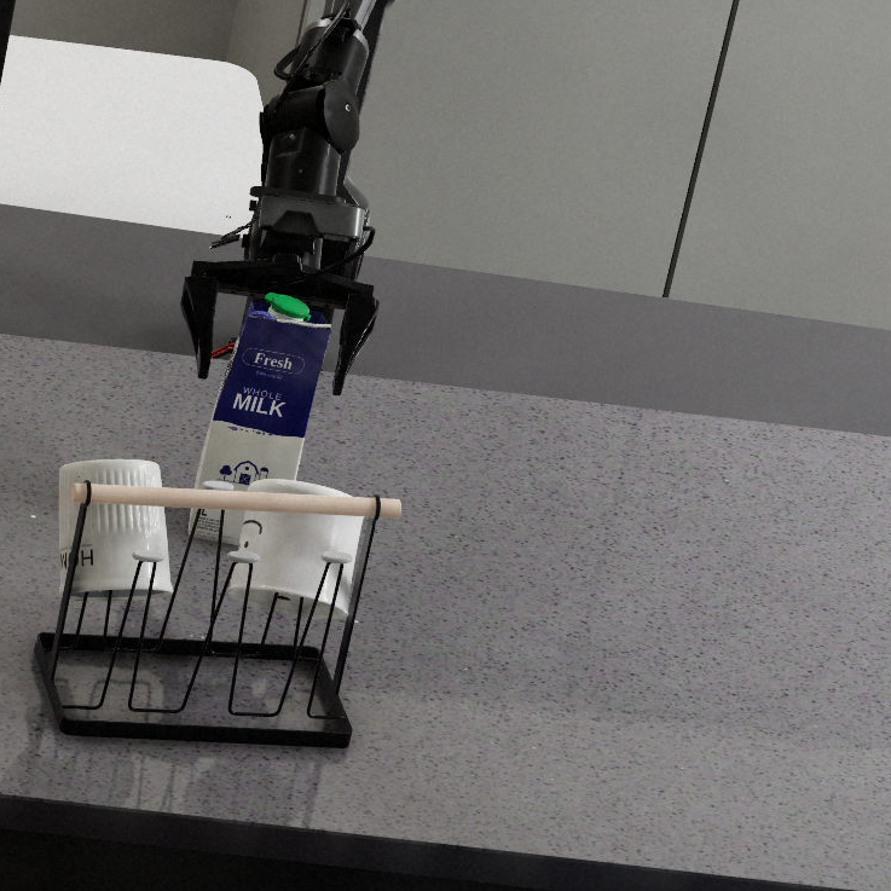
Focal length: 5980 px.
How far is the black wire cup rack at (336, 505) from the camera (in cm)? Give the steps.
True span ~ 19.3 cm
Opposite edges: (209, 742), (222, 481)
Span in the image = sqrt((222 - 209)**2 + (742 - 481)**2) = 261 px
Depth = focal length * true span / span in the image = 5980 * 19.3 / 261 = 442.2 cm
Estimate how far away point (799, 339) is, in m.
5.375
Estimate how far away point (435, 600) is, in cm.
468.3
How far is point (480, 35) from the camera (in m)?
6.317
